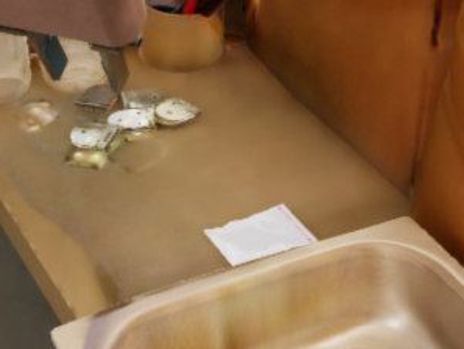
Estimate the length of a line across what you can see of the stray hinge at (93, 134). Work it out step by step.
Physical size ≈ 4.3 cm
Opposite edges: (71, 132), (116, 138)
Size in the image = √((116 − 71)² + (138 − 132)²) = 45 px
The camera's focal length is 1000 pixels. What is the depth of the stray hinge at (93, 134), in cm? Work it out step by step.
Depth = focal length × physical size / size in the image = 1000 × 4.3 / 45 = 95.6 cm
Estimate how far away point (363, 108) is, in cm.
82.1
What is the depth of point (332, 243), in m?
0.669
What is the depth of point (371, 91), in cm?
80.1
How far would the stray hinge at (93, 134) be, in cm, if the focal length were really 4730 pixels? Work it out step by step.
Depth = focal length × physical size / size in the image = 4730 × 4.3 / 45 = 452.0 cm
